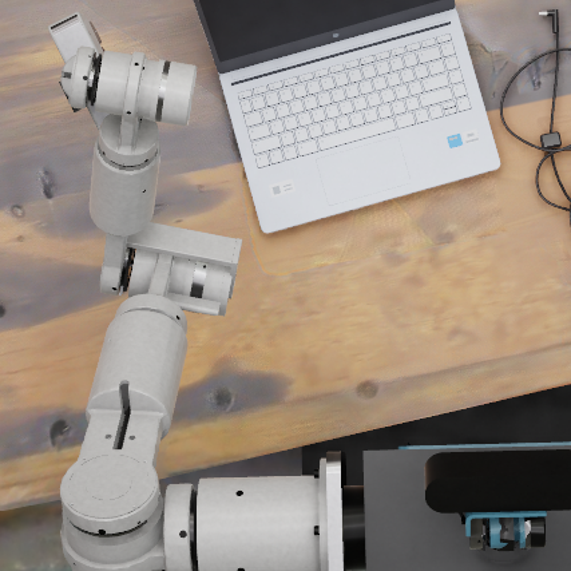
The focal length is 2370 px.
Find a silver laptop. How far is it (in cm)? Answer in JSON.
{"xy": [332, 135], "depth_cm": 306.0}
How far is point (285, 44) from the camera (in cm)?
305.2
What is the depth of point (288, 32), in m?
3.032
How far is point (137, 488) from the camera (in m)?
2.483
